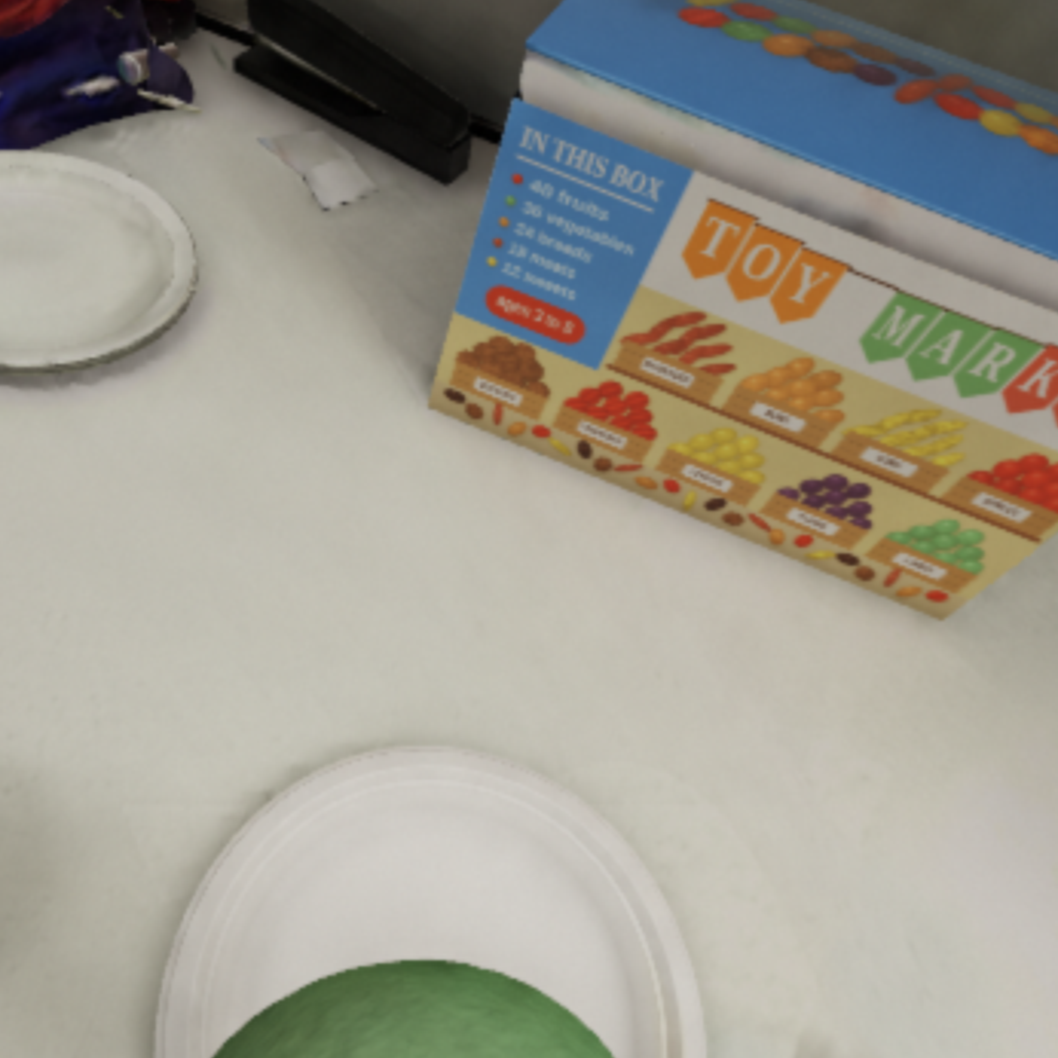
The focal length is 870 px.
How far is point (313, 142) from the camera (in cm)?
54.9
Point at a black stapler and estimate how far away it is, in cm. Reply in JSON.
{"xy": [347, 62], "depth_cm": 53.0}
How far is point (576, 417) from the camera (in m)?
0.415
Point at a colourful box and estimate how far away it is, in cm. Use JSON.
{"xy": [646, 282], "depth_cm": 34.8}
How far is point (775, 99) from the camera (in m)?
0.311
